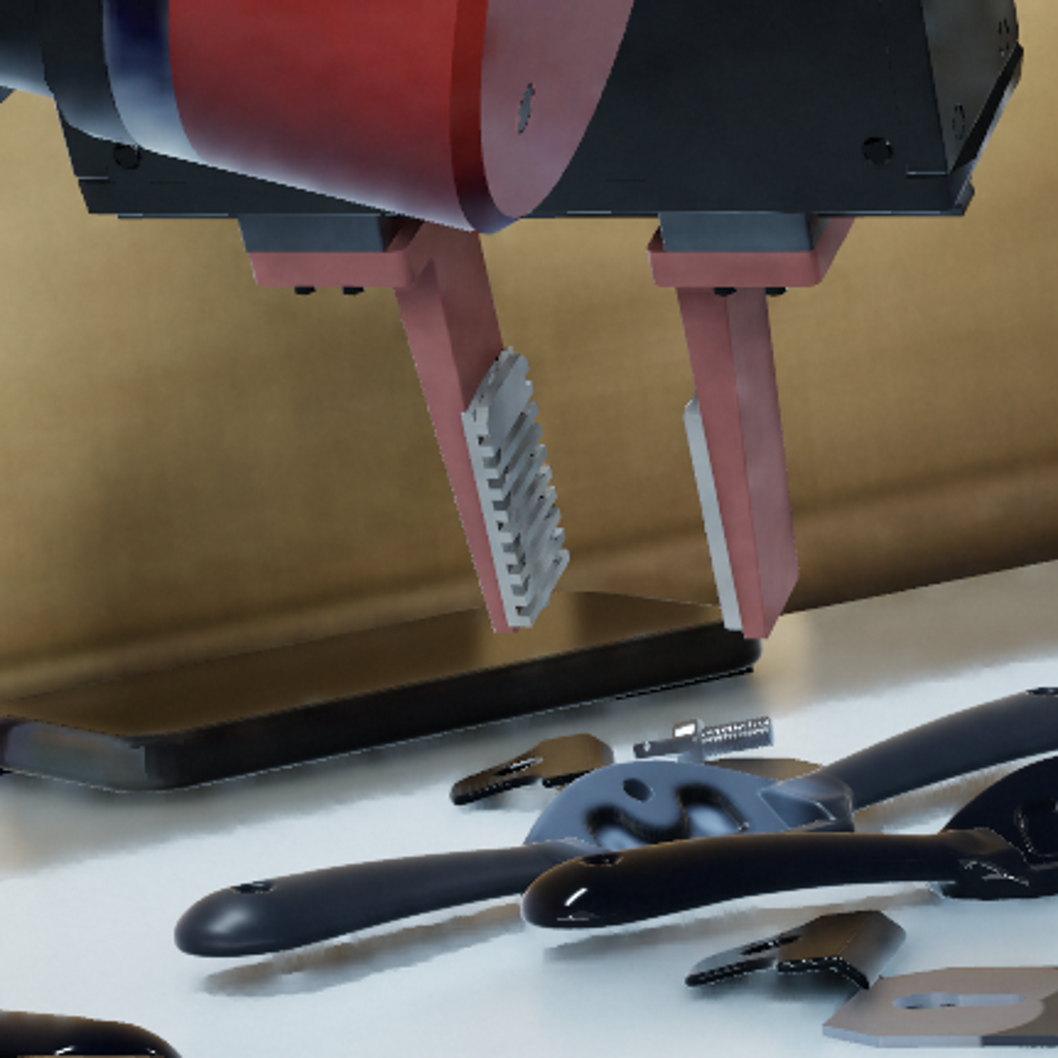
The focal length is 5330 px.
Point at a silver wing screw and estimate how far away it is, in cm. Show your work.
Location: (695, 742)
Opposite edges: (657, 740), (775, 740)
Size in the image = 775 − 657 = 118 px
Real size ≈ 2.2 cm
Depth = focal length × real size ÷ size in the image = 5330 × 2.2 ÷ 118 = 99.4 cm
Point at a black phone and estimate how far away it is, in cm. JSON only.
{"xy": [501, 676], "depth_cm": 106.6}
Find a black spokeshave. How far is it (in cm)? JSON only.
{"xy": [273, 907], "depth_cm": 84.8}
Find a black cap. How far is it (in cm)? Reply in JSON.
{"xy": [867, 948], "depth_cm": 81.8}
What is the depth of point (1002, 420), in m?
1.249
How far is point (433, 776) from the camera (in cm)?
102.3
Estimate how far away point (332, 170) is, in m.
0.454
